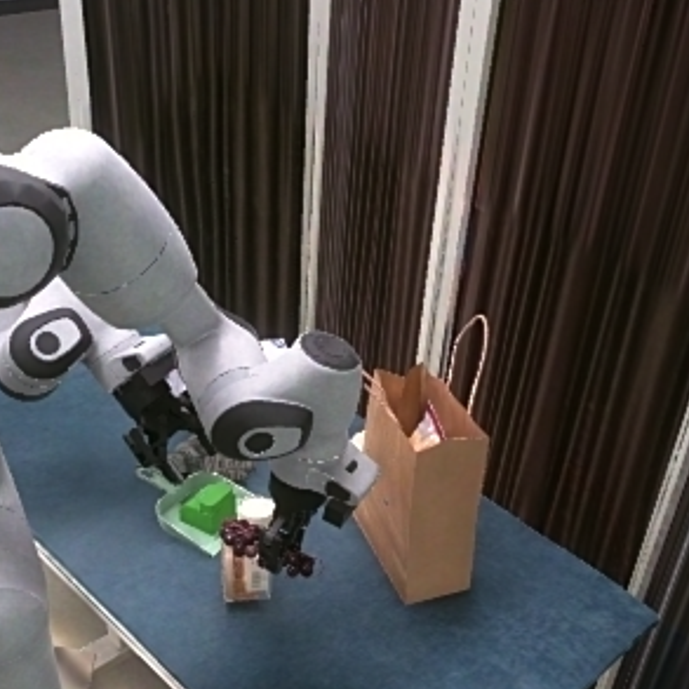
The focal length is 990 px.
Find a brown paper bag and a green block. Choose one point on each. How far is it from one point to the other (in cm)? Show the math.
Brown paper bag: pixel (429, 497), depth ≈ 130.6 cm
Green block: pixel (201, 506), depth ≈ 145.7 cm
Difference across the image ≈ 32.9 cm
Depth difference = 145.7 - 130.6 = 15.1 cm
Distance = sqrt(difference across the image^2 + depth difference^2) = sqrt(32.9^2 + 15.1^2) = 36.2 cm
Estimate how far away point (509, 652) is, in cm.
134.5
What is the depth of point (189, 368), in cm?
108.6
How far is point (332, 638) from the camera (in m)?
1.341
